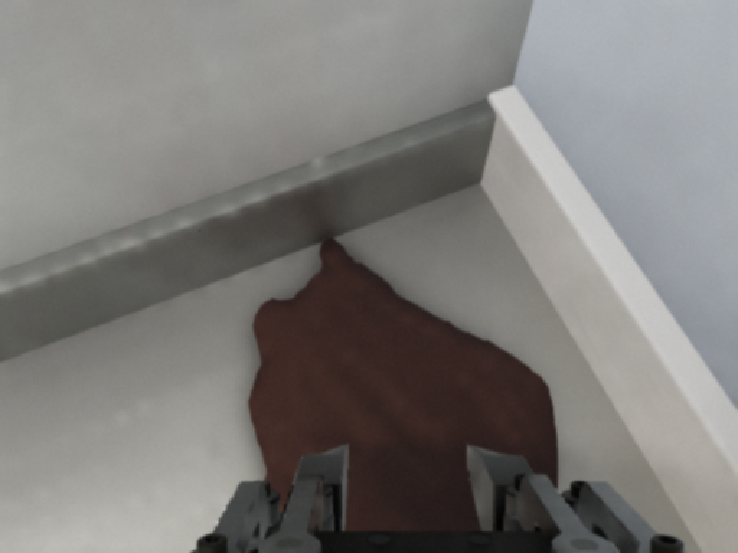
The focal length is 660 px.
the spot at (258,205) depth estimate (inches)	10
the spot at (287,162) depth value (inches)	10
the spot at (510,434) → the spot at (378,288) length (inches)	3
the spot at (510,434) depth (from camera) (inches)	10
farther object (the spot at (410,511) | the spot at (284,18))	spot at (410,511)
